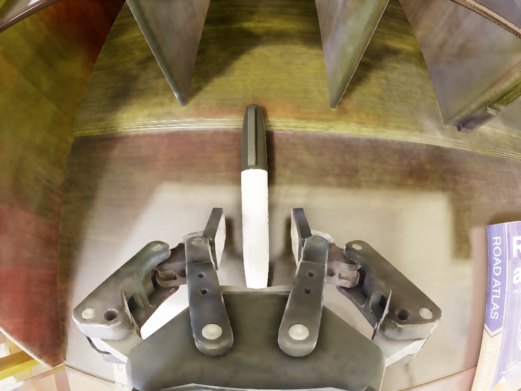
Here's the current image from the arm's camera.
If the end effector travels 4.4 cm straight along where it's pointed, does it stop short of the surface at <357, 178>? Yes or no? no
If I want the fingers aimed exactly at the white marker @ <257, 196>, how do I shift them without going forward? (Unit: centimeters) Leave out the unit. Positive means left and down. [+0.0, -1.4]
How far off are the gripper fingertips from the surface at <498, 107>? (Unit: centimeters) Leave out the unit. 22.4
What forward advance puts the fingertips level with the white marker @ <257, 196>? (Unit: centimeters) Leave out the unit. 0.6
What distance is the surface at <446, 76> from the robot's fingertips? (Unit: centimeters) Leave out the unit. 21.9
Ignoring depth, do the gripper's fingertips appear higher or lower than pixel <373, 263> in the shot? higher
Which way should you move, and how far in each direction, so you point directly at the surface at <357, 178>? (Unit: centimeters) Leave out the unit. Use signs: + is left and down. [-7.7, -1.8]
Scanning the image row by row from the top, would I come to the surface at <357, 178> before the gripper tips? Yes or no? yes
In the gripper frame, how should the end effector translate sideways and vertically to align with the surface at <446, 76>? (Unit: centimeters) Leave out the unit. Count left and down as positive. [-17.7, -11.3]
